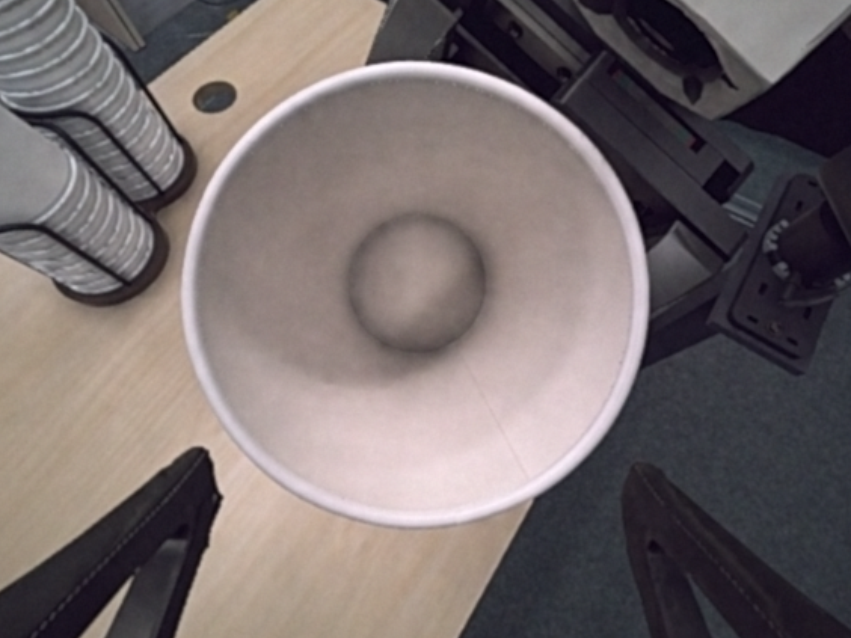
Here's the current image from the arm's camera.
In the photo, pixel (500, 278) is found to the right of the gripper.
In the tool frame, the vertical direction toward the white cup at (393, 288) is down.
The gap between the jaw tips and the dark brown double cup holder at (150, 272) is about 408 millimeters.
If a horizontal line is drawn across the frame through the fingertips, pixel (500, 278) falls above it.
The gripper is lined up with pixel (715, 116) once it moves 49 millimeters to the right and 72 millimeters up.
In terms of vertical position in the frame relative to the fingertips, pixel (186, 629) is further down.
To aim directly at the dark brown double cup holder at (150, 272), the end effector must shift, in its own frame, down.
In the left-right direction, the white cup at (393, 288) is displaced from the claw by 13 millimeters to the left.
